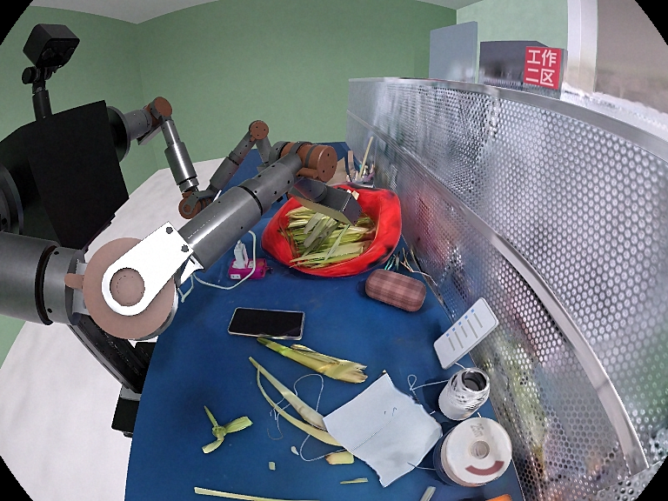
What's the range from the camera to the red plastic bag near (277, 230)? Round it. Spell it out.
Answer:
seventy-four centimetres
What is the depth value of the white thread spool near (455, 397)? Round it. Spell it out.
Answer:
thirty-six centimetres
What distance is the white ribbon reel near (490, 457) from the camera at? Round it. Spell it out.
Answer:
twenty-seven centimetres
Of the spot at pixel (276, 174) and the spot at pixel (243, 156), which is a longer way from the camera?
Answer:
the spot at pixel (243, 156)
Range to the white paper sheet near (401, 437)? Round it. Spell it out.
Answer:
thirty-six centimetres
